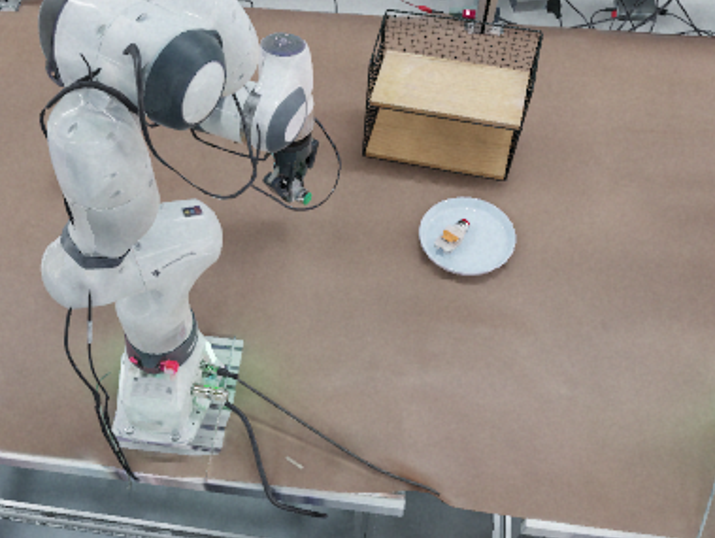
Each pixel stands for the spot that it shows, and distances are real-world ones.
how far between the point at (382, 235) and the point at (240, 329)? 0.35 m
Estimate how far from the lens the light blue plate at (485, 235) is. 1.56 m
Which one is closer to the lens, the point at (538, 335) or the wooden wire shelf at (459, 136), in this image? the point at (538, 335)
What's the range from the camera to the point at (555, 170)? 1.67 m
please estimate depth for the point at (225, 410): 1.34 m
